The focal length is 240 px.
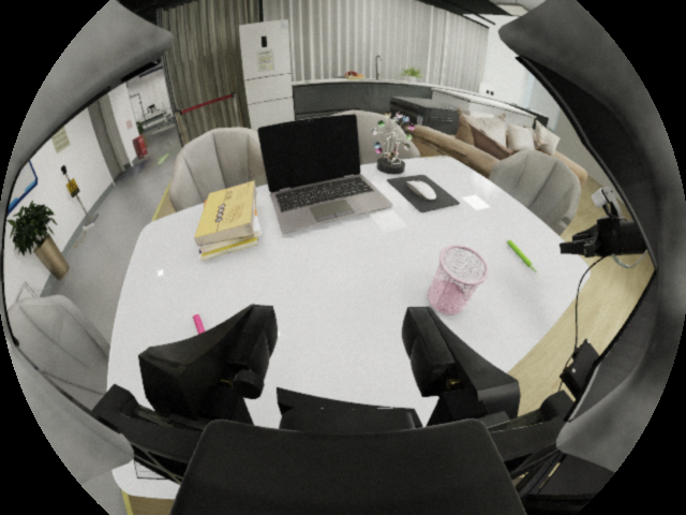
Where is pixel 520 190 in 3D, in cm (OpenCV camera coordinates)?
(85.8, -32.4, 90.5)

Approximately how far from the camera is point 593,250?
22.6 centimetres

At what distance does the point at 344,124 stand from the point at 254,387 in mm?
732

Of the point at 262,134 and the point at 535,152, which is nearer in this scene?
the point at 262,134

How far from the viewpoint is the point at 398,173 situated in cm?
76.4

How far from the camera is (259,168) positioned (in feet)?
2.919

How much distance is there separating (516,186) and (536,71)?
1.275 m

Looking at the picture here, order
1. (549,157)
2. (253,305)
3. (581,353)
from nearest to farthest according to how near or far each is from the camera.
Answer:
(253,305), (581,353), (549,157)

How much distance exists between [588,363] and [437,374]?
0.551 meters

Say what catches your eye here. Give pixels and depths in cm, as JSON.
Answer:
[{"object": "yellow thick book", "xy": [227, 222], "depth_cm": 48.6}, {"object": "pink pen holder", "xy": [436, 304], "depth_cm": 39.0}]

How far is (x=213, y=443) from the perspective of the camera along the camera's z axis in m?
0.020

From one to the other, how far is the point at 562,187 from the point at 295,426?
4.093 feet

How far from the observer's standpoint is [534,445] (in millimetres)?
31

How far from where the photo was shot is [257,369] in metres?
0.081

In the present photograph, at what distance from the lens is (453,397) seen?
0.060 meters

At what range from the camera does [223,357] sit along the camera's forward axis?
73 millimetres

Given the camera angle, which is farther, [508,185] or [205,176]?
[508,185]

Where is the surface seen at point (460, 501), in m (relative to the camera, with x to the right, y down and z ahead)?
(0.012, 0.026, 0.013)
